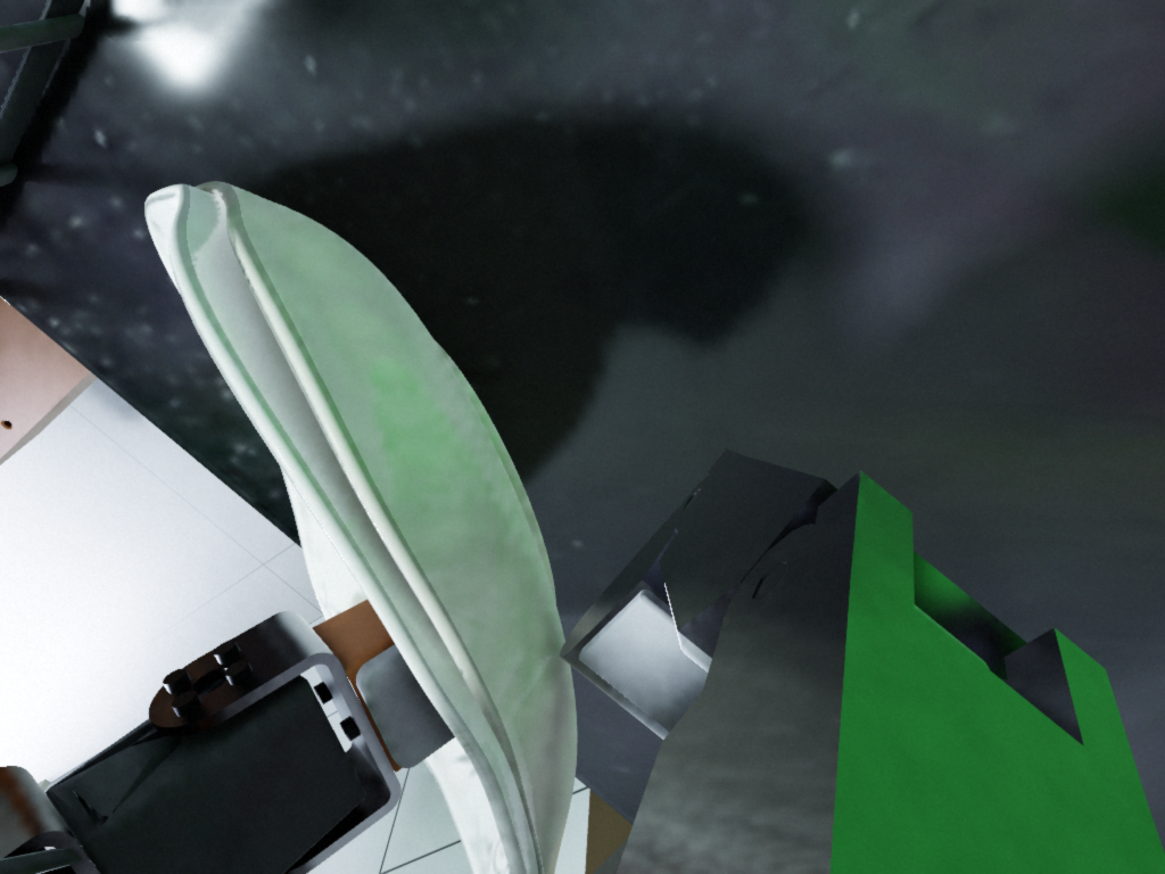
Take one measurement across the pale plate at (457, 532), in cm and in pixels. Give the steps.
True size ≈ 12.4 cm
Edge pixels: (297, 211), (575, 767)
Size in the image = √((575 − 297)² + (767 − 211)²) = 622 px
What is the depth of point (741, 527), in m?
0.100
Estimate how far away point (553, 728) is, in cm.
15.3
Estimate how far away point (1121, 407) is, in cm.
26.0
